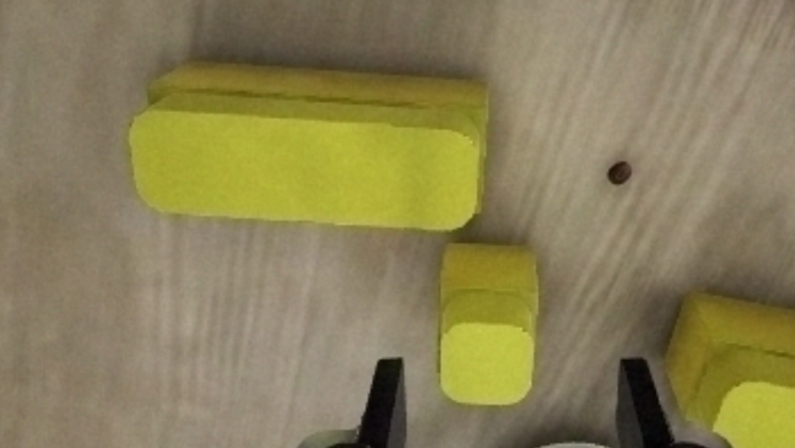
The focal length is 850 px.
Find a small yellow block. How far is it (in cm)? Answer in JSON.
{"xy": [487, 280], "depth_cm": 26.8}
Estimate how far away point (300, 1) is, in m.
0.260
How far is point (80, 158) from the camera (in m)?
0.283
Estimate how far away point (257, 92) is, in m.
0.235
